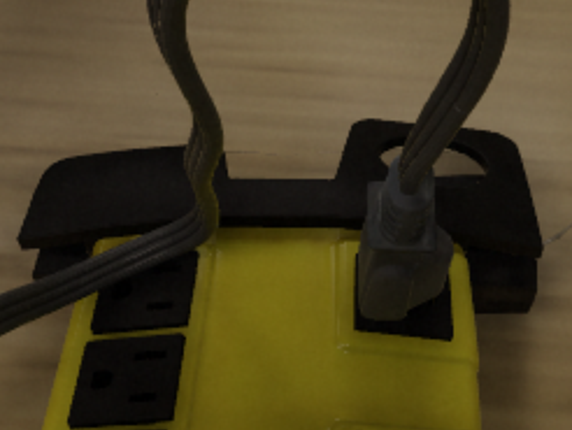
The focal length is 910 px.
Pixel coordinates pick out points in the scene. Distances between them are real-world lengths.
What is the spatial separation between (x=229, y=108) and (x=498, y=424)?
171mm

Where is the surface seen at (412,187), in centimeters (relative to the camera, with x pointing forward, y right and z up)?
(20.2, 2.8, 0.6)

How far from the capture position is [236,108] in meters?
0.38

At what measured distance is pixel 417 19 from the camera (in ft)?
1.33

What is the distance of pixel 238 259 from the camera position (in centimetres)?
26.9

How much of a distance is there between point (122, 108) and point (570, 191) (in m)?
0.18

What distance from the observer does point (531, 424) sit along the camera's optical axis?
27.6 centimetres

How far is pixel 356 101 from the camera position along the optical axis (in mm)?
374

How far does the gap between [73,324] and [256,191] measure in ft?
0.21

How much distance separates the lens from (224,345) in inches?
9.84

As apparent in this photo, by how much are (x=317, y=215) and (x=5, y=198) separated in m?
0.14

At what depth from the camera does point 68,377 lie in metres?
0.25

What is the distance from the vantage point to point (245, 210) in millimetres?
273

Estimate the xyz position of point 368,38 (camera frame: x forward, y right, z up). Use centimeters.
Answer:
(40.0, 3.6, 7.8)

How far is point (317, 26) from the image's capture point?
40.7 cm

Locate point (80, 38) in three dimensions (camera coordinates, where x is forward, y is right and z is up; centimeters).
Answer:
(41.0, -9.0, 7.8)
